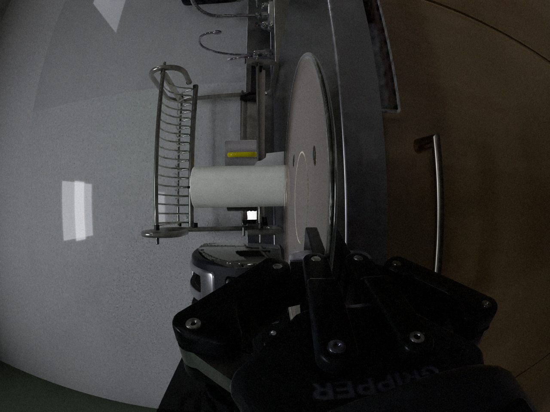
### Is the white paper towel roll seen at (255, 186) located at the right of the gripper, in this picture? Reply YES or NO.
NO

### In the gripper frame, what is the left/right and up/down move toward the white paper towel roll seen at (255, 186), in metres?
It's 0.062m to the left and 0.053m down in the gripper's frame.

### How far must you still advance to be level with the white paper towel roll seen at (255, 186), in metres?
The white paper towel roll seen at (255, 186): 0.340m.

